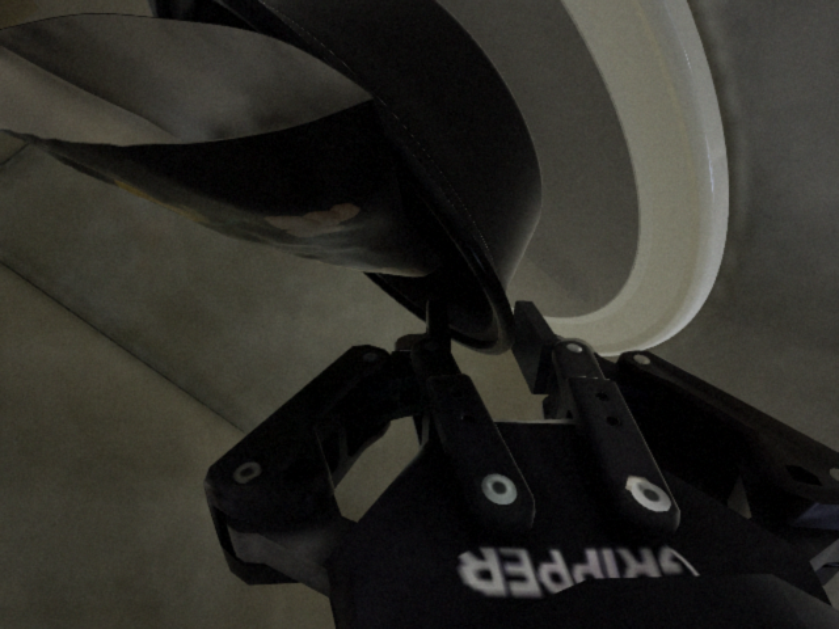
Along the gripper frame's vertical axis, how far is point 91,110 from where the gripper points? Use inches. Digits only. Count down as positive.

-3.1

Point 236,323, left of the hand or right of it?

left

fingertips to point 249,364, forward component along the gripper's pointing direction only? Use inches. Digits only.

6.0

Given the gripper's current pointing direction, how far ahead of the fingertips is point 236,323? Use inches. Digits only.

6.3

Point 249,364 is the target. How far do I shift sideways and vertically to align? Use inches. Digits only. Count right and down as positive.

(-6.8, +4.6)

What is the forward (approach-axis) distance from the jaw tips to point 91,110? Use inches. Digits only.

0.3

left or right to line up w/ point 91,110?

left

